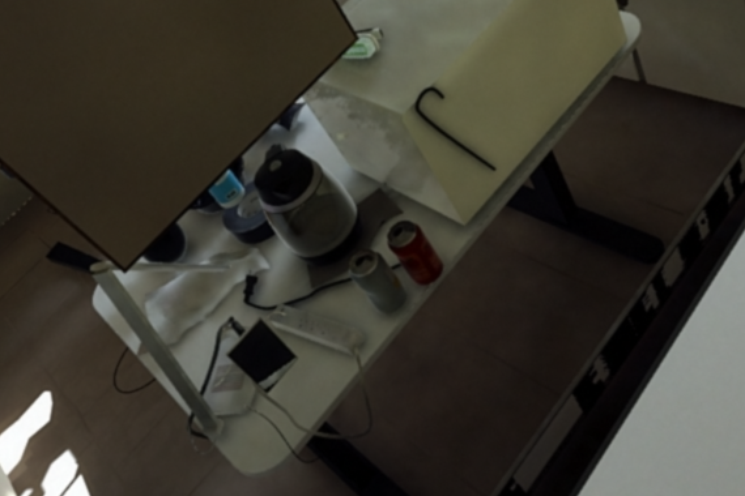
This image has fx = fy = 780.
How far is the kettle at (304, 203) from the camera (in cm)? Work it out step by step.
True size ≈ 24.0 cm
Opposite edges: (264, 159), (346, 251)
Size in pixels = √((346 − 264)² + (251 − 159)²) = 123 px
Distance from the camera = focal length × true size / size in pixels = 780 × 24.0 / 123 = 152.2 cm
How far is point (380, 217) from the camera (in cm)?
157.7
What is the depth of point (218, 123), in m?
1.02
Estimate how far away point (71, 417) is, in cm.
268.7
